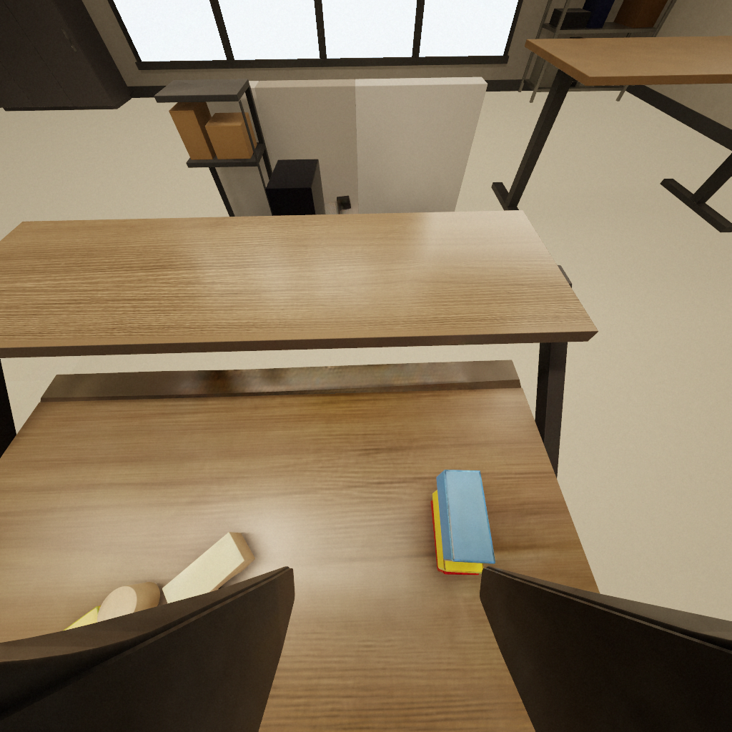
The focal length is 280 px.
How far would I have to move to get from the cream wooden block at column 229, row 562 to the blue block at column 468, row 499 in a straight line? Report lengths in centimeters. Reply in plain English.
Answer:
Taking depth into account, the cream wooden block at column 229, row 562 and the blue block at column 468, row 499 are 21.2 cm apart.
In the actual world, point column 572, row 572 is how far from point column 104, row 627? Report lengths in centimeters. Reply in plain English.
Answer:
Going straight from point column 572, row 572 to point column 104, row 627 covers 35.7 cm.
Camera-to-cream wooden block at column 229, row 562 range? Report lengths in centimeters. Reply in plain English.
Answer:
The depth of the cream wooden block at column 229, row 562 is 24.1 cm.
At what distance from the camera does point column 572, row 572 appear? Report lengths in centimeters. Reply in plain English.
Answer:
Relative to the camera, point column 572, row 572 sits at a depth of 25.8 cm.
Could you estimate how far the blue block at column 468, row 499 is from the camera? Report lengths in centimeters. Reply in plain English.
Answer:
The camera is separated from the blue block at column 468, row 499 by 21.2 cm.
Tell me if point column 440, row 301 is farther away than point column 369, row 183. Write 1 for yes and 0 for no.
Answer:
0
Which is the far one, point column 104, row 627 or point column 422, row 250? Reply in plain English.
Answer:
Comparing point column 104, row 627 with point column 422, row 250, the object at greater depth is point column 422, row 250.
